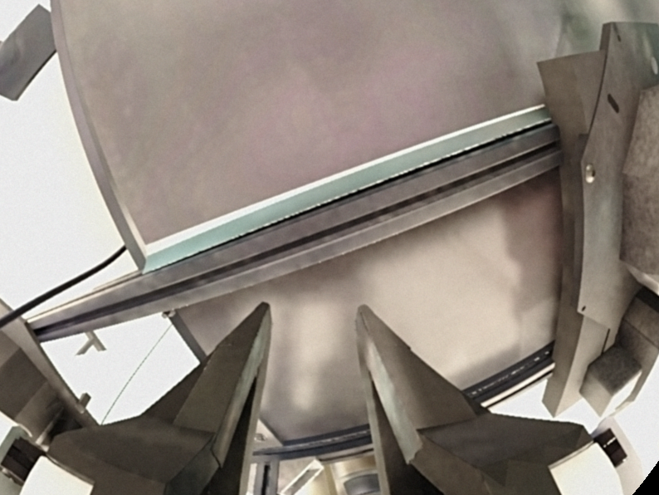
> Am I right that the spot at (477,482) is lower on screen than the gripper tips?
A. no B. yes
B
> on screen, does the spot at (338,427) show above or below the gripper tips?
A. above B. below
B
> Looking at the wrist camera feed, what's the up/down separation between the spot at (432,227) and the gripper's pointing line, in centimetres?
up 1.7 cm
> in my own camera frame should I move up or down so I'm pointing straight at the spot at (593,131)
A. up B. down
A
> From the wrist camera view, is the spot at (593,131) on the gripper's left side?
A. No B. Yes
A
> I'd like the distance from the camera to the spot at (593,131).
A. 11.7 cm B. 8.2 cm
B
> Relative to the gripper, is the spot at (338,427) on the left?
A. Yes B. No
B
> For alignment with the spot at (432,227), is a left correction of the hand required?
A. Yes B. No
B
